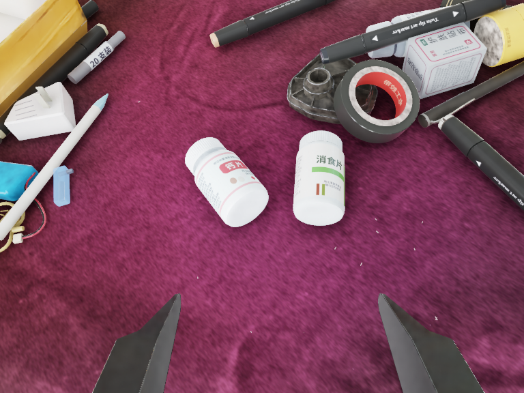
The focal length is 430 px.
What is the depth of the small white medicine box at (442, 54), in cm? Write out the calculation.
Real span ≈ 4.8 cm
Opposite edges: (435, 30), (453, 89)
Span in pixels = sqrt((453 - 435)^2 + (89 - 30)^2) = 62 px
Depth = focal length * real span / span in pixels = 430 * 4.8 / 62 = 33.3 cm
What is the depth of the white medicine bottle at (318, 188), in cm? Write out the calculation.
Real span ≈ 5.7 cm
Opposite edges: (318, 141), (318, 225)
Span in pixels = 225 - 141 = 84 px
Depth = focal length * real span / span in pixels = 430 * 5.7 / 84 = 29.2 cm
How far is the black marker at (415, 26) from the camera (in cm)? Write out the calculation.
Real span ≈ 8.1 cm
Opposite edges: (363, 43), (465, 12)
Span in pixels = sqrt((465 - 363)^2 + (43 - 12)^2) = 107 px
Depth = focal length * real span / span in pixels = 430 * 8.1 / 107 = 32.6 cm
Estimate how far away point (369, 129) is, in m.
0.308
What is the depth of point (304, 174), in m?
0.284
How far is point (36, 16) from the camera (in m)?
0.363
